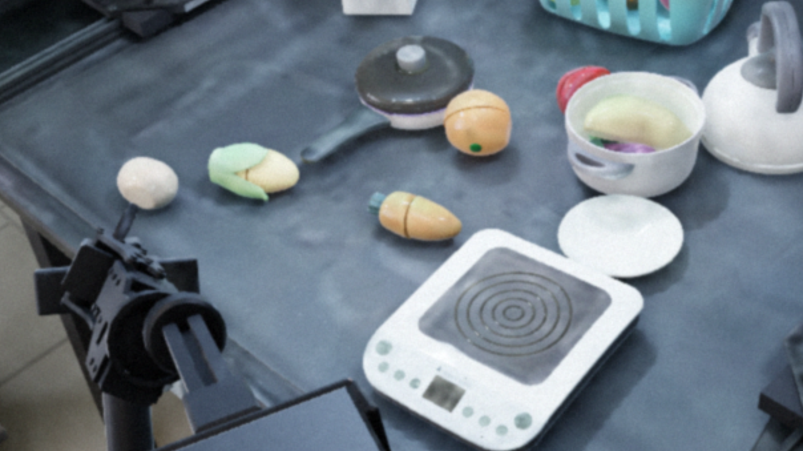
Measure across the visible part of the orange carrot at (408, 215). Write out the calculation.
Real size ≈ 8.5 cm
Edge pixels: (368, 205), (461, 228)
Size in the image = √((461 - 368)² + (228 - 205)²) = 96 px
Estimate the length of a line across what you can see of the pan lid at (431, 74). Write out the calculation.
Real size ≈ 11.3 cm
Edge pixels: (355, 74), (474, 74)
Size in the image = 474 - 355 = 119 px
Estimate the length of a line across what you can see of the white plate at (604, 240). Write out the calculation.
Real size ≈ 10.0 cm
Edge pixels: (558, 236), (683, 236)
Size in the image = 683 - 558 = 125 px
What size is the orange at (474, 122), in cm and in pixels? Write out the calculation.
Real size ≈ 6.0 cm
Edge pixels: (444, 122), (511, 122)
Size in the image = 511 - 444 = 67 px
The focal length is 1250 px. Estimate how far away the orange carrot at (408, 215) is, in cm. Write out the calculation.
Depth = focal length · real size / size in the image = 1250 · 8.5 / 96 = 110.7 cm
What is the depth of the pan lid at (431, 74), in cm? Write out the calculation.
Depth = focal length · real size / size in the image = 1250 · 11.3 / 119 = 118.7 cm
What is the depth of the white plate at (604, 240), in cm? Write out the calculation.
Depth = focal length · real size / size in the image = 1250 · 10.0 / 125 = 100.0 cm
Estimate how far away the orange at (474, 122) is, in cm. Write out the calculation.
Depth = focal length · real size / size in the image = 1250 · 6.0 / 67 = 111.9 cm
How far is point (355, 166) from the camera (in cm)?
115.4
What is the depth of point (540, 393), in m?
0.890
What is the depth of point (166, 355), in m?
0.607
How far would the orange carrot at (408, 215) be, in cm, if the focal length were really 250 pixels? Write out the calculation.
Depth = focal length · real size / size in the image = 250 · 8.5 / 96 = 22.1 cm
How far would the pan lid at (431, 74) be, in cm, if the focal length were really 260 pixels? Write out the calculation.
Depth = focal length · real size / size in the image = 260 · 11.3 / 119 = 24.7 cm
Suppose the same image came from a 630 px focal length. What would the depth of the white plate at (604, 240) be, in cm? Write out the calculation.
Depth = focal length · real size / size in the image = 630 · 10.0 / 125 = 50.4 cm
